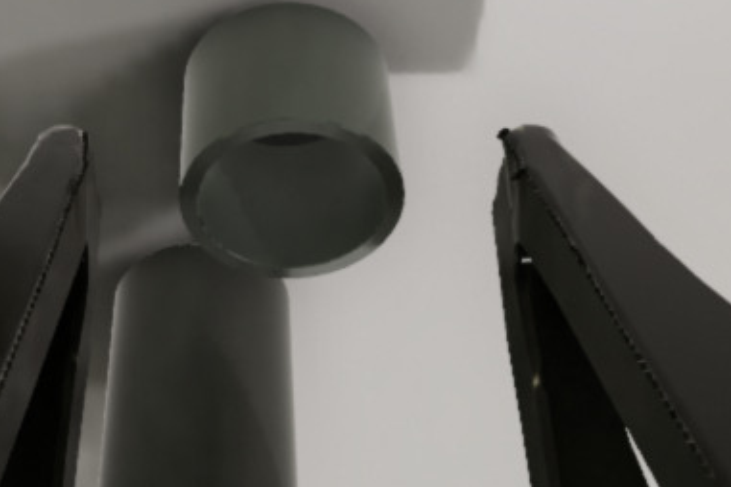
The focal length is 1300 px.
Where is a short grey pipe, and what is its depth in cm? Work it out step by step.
Position in the image: (344, 188)
Edges: (291, 2), (291, 278)
Apparent span = 278 - 2 = 276 px
Actual span ≈ 3.3 cm
Depth = focal length * actual span / apparent span = 1300 * 3.3 / 276 = 15.5 cm
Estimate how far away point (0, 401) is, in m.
0.098
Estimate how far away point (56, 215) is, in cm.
12.4
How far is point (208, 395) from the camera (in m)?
0.166
